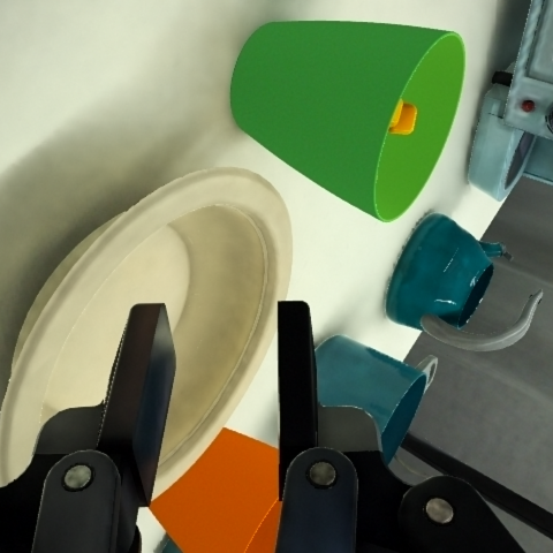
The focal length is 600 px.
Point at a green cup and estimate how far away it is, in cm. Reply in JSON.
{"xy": [319, 89], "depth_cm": 22.6}
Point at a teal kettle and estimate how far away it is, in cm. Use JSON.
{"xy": [455, 260], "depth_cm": 57.4}
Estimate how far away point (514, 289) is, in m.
1.087
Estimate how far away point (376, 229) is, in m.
0.499
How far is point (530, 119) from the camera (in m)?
0.561
